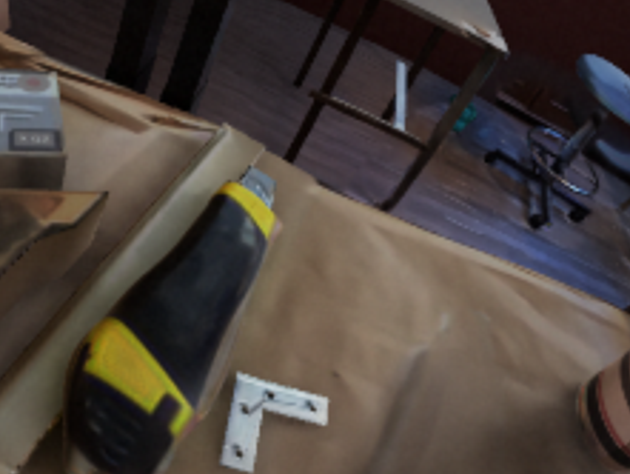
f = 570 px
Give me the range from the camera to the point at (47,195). Somewhere near 7.2 in.
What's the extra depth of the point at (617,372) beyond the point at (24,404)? Close to 4.0 in.
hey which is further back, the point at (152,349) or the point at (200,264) The point at (200,264) is further.
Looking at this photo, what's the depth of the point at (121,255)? The camera is 8.6 in from the point at (121,255).
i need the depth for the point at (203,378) Close to 7.4 in.
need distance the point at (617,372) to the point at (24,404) They're about 10.7 in apart.
